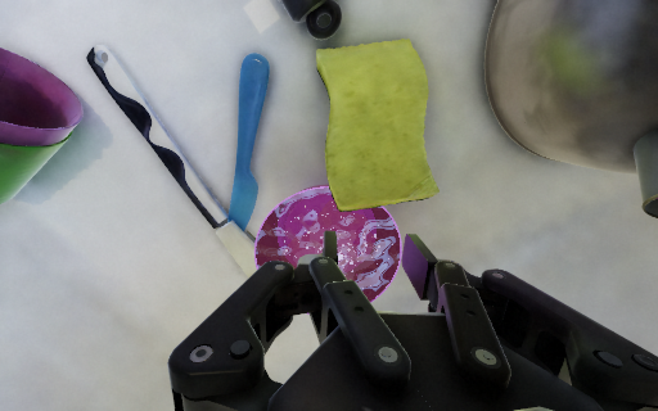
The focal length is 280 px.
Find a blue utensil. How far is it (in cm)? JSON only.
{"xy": [258, 66], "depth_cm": 21.4}
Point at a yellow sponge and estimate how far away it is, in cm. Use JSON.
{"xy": [378, 126], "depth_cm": 19.3}
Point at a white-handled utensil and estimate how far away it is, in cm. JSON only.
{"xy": [139, 116], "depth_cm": 22.3}
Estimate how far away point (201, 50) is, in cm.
21.6
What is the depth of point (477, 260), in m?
0.289
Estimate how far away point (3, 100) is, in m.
0.215
